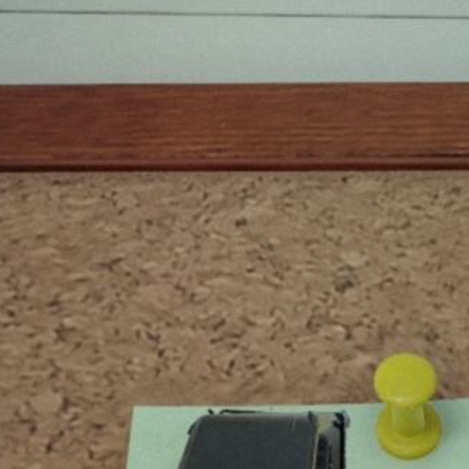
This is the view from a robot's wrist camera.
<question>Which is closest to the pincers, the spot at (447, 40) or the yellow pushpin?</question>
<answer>The yellow pushpin</answer>
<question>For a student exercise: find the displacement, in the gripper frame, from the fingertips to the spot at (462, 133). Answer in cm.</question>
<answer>0.7 cm right; 1.8 cm up; 6.9 cm forward</answer>
